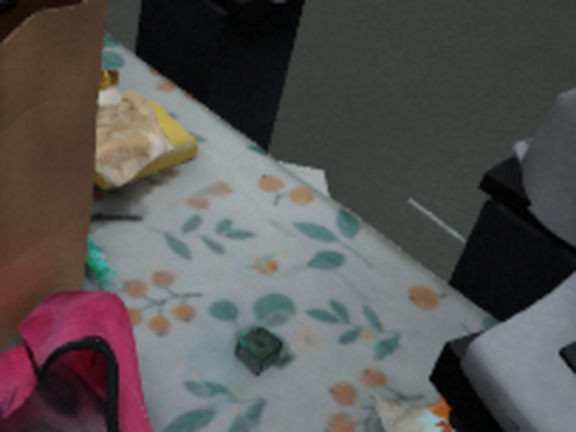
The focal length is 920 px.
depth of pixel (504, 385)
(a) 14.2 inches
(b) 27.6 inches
a

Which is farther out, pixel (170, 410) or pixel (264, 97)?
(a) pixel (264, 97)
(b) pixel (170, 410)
a

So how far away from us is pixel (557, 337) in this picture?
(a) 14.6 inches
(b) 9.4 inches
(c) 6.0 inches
a

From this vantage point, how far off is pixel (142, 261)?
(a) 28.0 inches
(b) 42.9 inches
a

